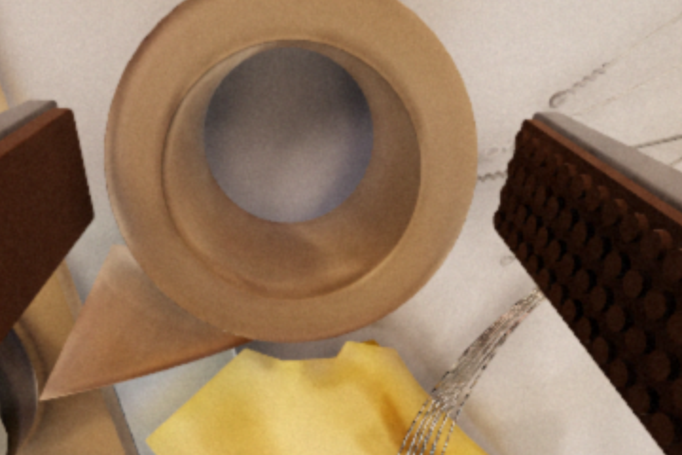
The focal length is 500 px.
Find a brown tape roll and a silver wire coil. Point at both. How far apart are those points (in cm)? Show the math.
Brown tape roll: pixel (133, 315), depth ≈ 11.7 cm
Silver wire coil: pixel (518, 309), depth ≈ 13.2 cm
Offset across the image ≈ 9.8 cm
Depth offset = 13.2 − 11.7 = 1.5 cm
Straight-line distance = √(offset across the image² + depth offset²) = √(9.8² + 1.5²) = 9.9 cm
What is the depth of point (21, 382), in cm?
13.8
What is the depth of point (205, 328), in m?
0.108
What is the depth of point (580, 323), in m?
0.064
